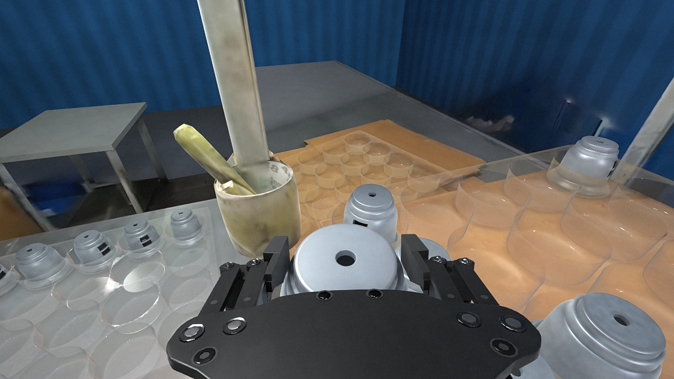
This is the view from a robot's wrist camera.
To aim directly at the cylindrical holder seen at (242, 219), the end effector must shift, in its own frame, down.
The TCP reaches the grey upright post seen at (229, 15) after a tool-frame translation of 10.4 centimetres to the left, 16.2 centimetres up and 16.1 centimetres forward.
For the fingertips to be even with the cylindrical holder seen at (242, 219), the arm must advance 15.8 centimetres.
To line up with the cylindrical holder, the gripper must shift left.
